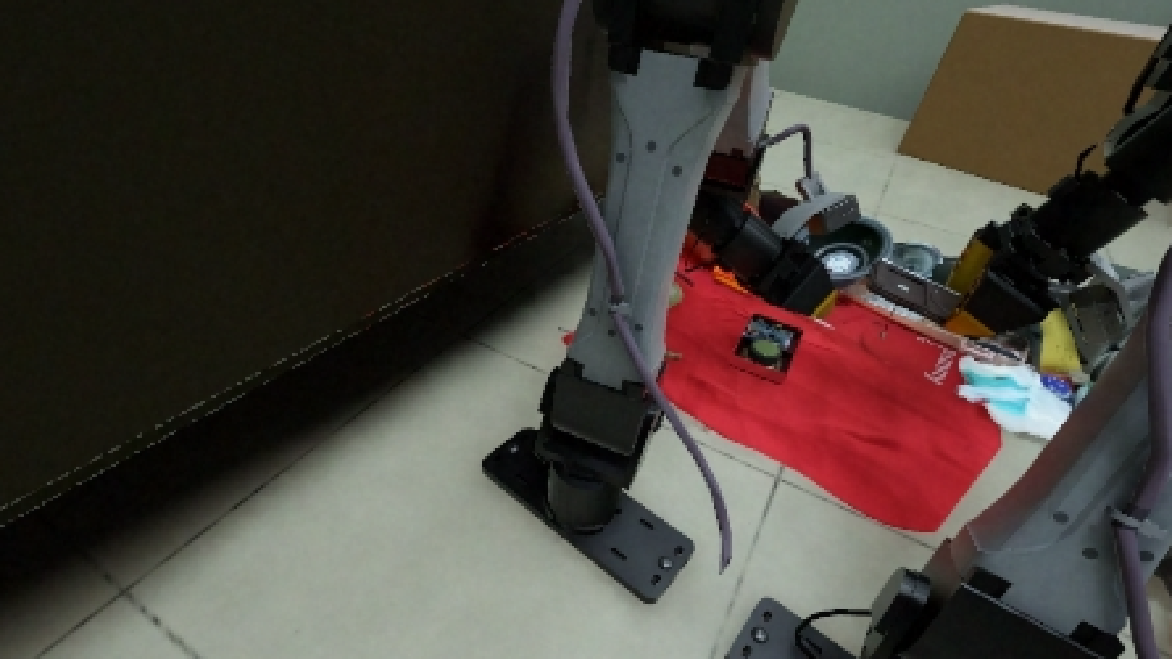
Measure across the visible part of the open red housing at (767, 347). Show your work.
True size ≈ 7.0 cm
Edges: (740, 337), (794, 358)
Apparent size = sqrt((794 - 740)^2 + (358 - 337)^2) = 58 px
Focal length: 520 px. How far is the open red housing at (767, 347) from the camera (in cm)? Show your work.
Distance from the camera = focal length * true size / apparent size = 520 * 7.0 / 58 = 62.8 cm
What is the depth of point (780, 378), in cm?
60.9
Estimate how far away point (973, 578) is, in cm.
25.9
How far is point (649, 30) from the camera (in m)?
0.26
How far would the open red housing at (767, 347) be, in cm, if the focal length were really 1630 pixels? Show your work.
Distance from the camera = focal length * true size / apparent size = 1630 * 7.0 / 58 = 196.7 cm
